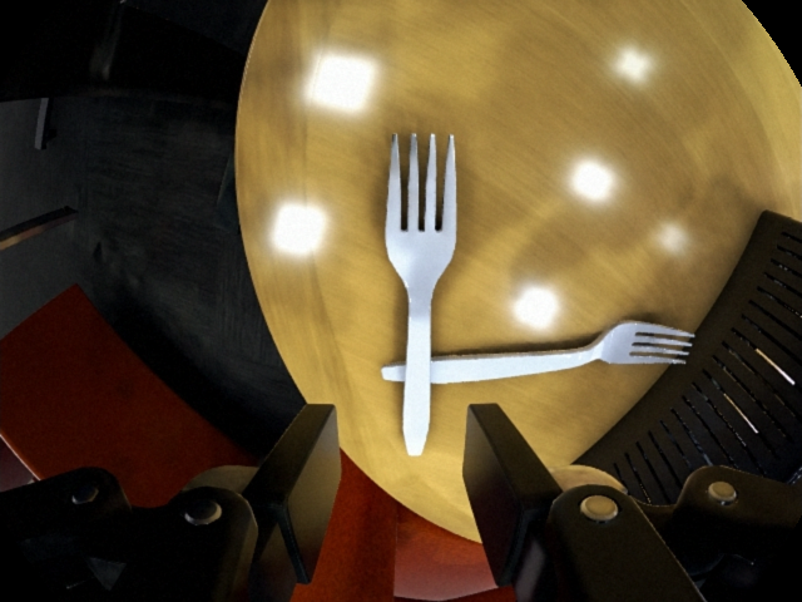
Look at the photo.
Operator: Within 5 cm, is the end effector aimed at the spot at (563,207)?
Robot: nope
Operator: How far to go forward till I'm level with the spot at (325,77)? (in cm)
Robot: 2.7 cm
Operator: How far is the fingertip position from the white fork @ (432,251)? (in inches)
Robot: 2.7 in
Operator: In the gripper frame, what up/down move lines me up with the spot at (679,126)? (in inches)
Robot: up: 4.4 in
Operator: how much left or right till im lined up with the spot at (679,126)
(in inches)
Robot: right: 5.0 in
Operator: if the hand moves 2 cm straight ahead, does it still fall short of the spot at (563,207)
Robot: yep
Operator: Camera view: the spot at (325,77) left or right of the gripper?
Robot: left
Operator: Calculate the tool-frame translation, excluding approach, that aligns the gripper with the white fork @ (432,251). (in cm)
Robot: right: 1.1 cm, then up: 4.8 cm
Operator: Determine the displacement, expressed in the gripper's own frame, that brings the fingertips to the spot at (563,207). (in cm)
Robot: right: 6.4 cm, then up: 6.7 cm, then forward: 4.3 cm
